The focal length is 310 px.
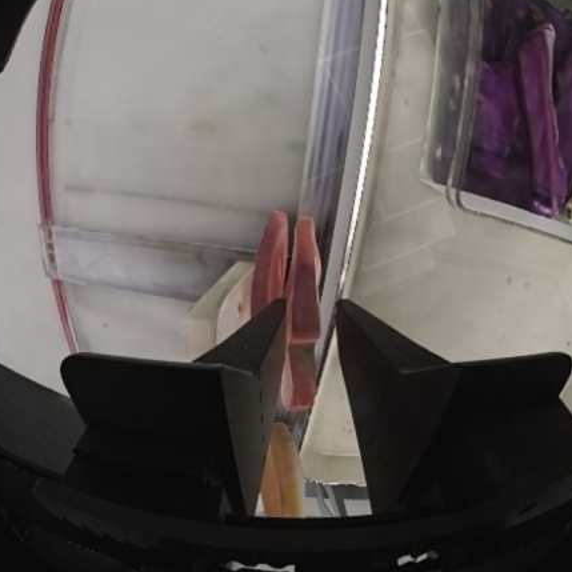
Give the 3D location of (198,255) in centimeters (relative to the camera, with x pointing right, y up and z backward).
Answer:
(-4.6, 1.6, -15.7)

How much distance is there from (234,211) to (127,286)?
0.080 metres

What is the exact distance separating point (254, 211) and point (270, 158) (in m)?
0.028

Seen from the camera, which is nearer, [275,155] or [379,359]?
[379,359]

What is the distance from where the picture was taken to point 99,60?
11.4 centimetres

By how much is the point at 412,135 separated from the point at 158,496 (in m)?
0.156

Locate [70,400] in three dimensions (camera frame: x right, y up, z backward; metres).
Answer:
(-1.278, -0.682, -1.442)

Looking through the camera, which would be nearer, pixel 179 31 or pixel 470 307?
pixel 179 31

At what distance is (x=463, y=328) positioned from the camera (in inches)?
6.67

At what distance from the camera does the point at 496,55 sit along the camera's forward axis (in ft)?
0.284

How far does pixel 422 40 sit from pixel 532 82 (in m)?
0.054

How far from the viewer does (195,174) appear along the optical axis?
0.469ft

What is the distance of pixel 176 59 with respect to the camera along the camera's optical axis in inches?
4.57

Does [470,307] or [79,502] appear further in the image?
[470,307]

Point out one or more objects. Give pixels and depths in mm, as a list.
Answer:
- clear plastic holder [128, 262]: 162 mm
- red tomato slice [294, 382]: 127 mm

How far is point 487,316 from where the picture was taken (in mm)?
165

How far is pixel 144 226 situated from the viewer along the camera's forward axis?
0.514ft

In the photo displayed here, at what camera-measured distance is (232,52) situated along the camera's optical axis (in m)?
0.115
